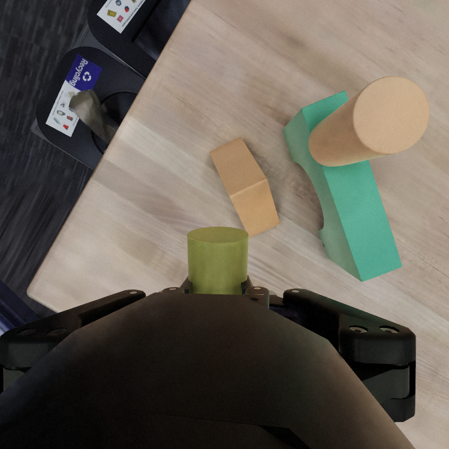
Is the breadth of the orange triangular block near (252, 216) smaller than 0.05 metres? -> yes
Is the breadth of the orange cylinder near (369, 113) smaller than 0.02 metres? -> no
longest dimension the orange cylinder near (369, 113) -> 0.073 metres
